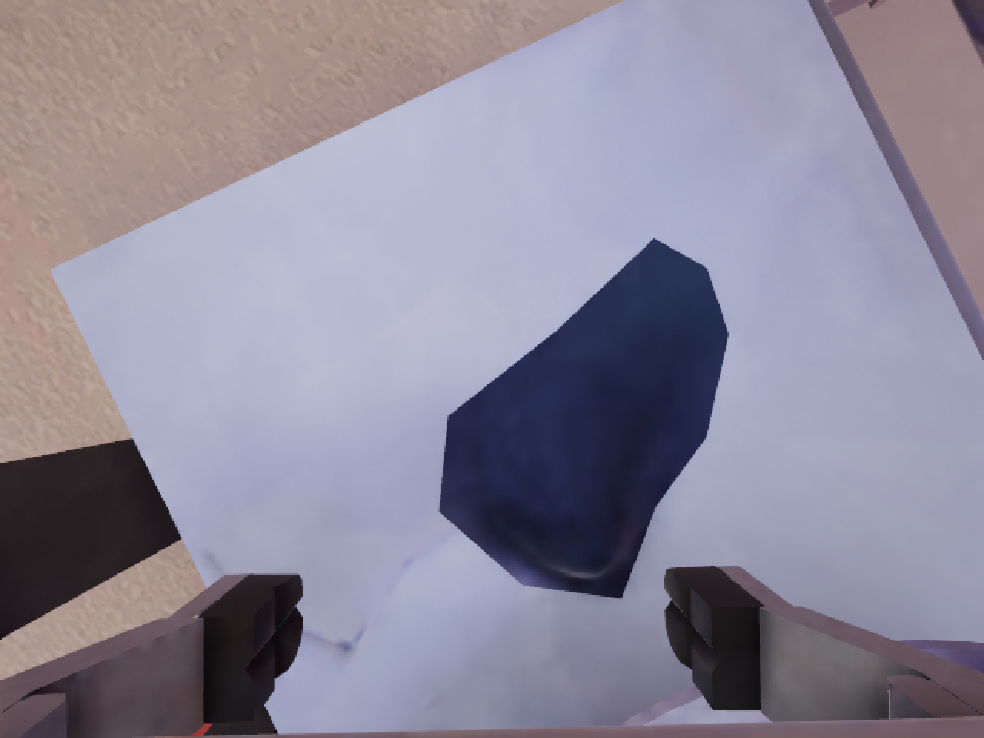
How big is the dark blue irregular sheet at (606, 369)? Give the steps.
Actual size ≈ 21.3 cm
Edge pixels: (502, 567), (671, 248)
Size in the image = √((671 − 502)² + (567 − 248)²) = 361 px
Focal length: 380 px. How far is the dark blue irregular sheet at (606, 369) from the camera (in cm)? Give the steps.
Distance from the camera = focal length × actual size ÷ size in the image = 380 × 21.3 ÷ 361 = 22.4 cm
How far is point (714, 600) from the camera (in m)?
0.069
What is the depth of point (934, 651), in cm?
12.2
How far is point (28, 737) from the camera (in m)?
0.043
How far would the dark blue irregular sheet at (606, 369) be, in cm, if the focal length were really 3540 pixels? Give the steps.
Distance from the camera = focal length × actual size ÷ size in the image = 3540 × 21.3 ÷ 361 = 208.9 cm
